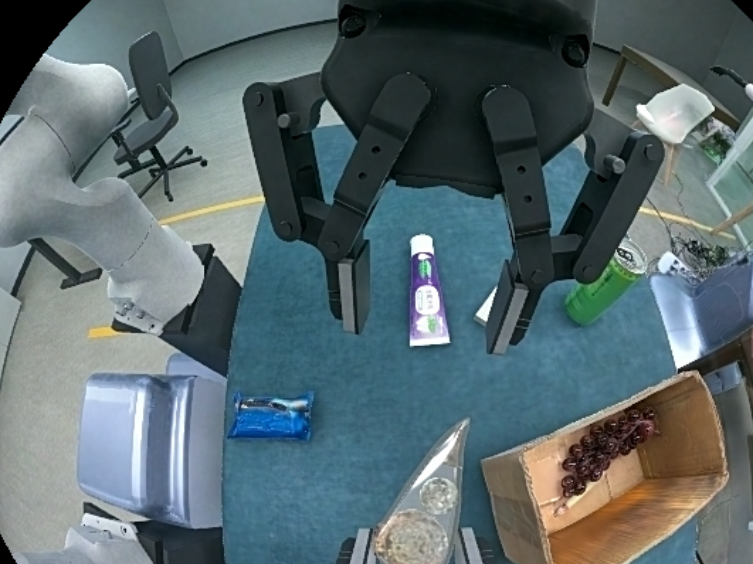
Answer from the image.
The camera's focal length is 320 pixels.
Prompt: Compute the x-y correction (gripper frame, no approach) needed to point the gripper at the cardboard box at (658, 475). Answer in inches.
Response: Aligning the claw with the cardboard box at (658, 475) in the gripper frame takes 12.9 inches right and 3.8 inches down.

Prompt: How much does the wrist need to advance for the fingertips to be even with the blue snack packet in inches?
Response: 8.3 inches in the pointing direction.

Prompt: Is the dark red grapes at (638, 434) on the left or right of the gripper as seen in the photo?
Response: Confirmed: right.

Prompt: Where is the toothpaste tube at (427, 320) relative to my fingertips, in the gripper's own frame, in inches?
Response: Go 0.8 inches right, 4.2 inches up and 11.5 inches forward.

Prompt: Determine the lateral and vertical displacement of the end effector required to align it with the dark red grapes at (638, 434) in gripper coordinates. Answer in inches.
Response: In the gripper's own frame, pointing the fingers straight at the dark red grapes at (638, 434) calls for a shift of 10.9 inches right and 1.2 inches down.

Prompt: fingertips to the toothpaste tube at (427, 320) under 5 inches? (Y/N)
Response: N

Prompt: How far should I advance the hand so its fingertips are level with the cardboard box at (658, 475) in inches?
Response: That'd be 6.9 inches.

